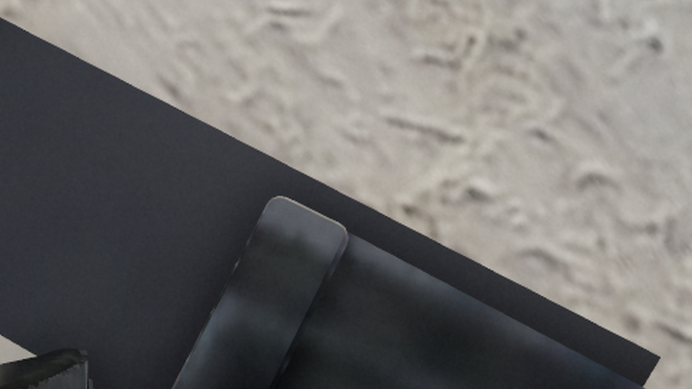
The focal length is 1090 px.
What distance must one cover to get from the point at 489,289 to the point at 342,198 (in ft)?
0.056

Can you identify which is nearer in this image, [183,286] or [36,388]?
[36,388]

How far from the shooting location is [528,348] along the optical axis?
0.319 feet

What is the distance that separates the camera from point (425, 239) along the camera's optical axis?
0.356 feet

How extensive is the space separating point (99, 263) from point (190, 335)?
0.039 feet

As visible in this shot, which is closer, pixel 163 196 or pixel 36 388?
pixel 36 388

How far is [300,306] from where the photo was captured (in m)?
0.095

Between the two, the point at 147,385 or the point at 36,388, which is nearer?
the point at 36,388

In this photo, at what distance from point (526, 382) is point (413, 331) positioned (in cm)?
1.1

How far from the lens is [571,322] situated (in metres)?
0.107

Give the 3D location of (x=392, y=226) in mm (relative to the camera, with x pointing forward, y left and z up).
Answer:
(109, -5, -3)

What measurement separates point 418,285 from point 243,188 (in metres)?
0.022

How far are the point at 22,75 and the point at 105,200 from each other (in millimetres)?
16

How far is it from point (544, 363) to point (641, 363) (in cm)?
1.4

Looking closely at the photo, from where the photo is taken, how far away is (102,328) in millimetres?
108

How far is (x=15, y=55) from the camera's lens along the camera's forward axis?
11.4 centimetres

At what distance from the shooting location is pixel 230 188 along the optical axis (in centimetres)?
11.0

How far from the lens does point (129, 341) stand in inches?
4.23

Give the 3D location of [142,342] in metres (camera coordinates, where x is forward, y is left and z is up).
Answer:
(0.107, 0.020, -0.015)

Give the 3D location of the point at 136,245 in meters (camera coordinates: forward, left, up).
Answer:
(0.109, 0.021, -0.005)

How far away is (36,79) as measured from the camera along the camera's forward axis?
0.113m
